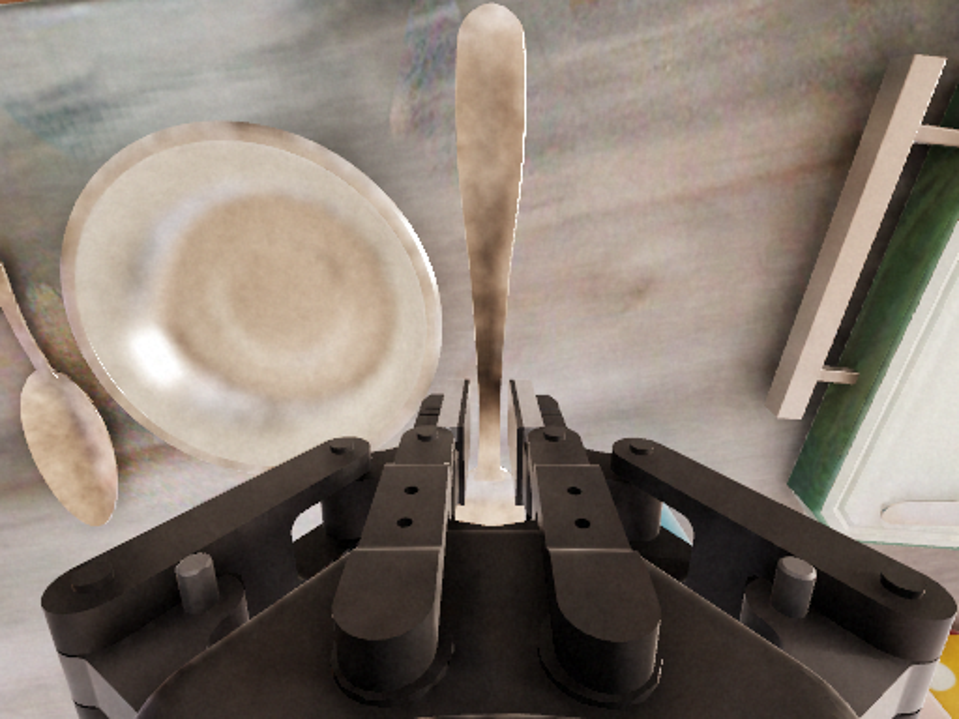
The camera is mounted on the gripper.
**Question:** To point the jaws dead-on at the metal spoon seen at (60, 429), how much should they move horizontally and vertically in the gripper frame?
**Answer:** 0.212 m to the left / 0.047 m down

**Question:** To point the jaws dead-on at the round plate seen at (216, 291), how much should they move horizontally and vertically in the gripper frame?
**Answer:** 0.121 m to the left / 0.023 m up

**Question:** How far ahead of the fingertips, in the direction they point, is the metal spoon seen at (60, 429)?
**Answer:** 0.087 m

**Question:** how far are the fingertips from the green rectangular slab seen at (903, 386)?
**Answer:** 0.196 m

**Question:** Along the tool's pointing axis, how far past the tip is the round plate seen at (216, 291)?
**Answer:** 0.084 m

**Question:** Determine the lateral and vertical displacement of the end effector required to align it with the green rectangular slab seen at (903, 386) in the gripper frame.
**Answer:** 0.182 m to the right / 0.016 m down

